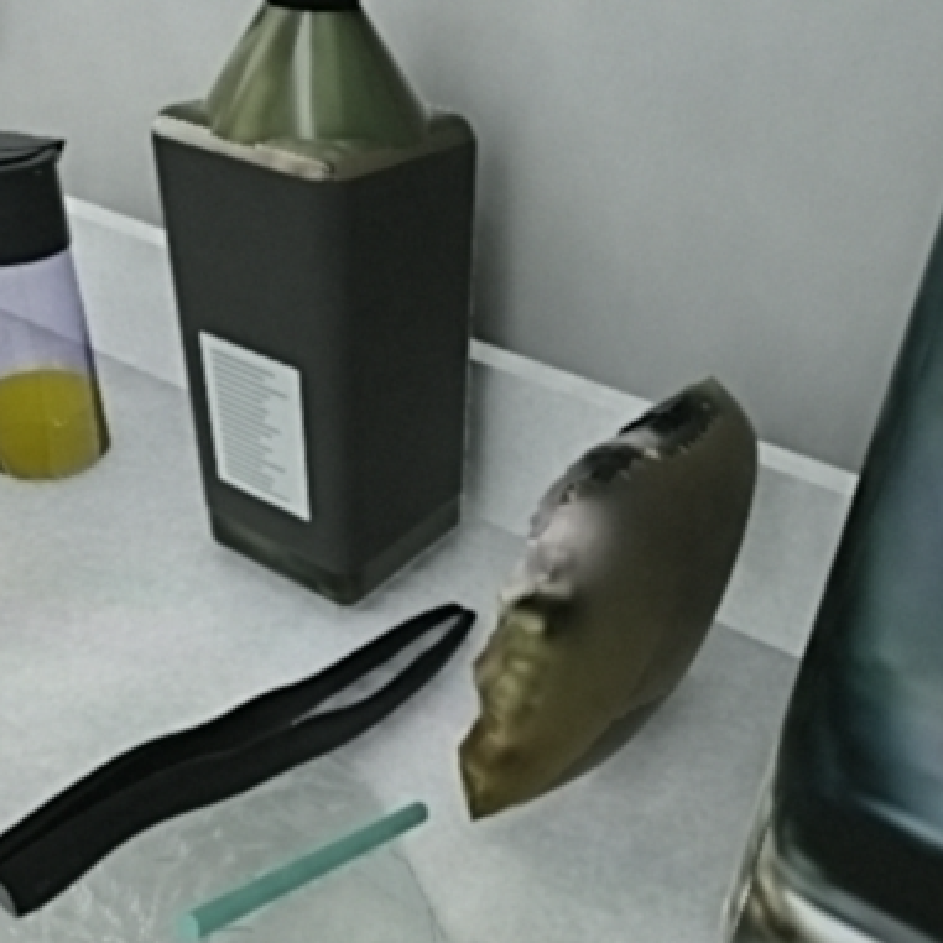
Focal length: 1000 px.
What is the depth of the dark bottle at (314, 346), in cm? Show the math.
Real span ≈ 26.1 cm
Endpoints: (314, 12), (314, 593)
Apparent span = 593 - 12 = 581 px
Depth = focal length × real span / apparent span = 1000 × 26.1 / 581 = 44.9 cm
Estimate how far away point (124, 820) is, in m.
0.328
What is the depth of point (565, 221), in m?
0.489
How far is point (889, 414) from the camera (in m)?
0.226
